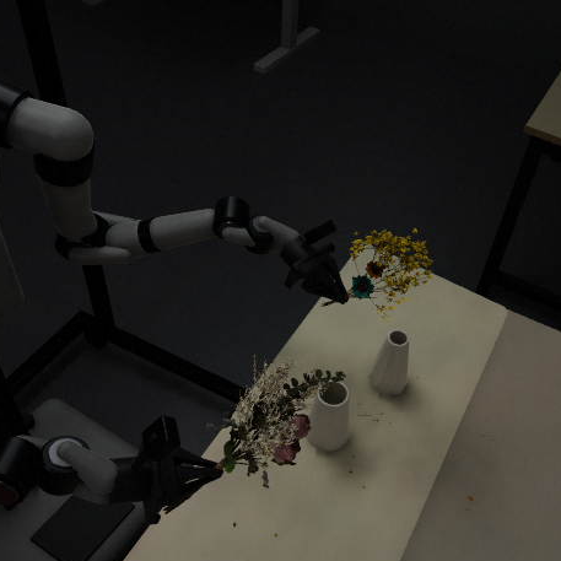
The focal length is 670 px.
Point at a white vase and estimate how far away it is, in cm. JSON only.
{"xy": [394, 379], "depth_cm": 129.2}
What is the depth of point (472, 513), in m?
1.175
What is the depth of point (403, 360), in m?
1.266
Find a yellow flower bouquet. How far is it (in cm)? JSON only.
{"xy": [360, 289], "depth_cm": 112.8}
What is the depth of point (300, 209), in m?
2.901
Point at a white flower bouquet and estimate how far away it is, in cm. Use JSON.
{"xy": [284, 447], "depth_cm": 85.3}
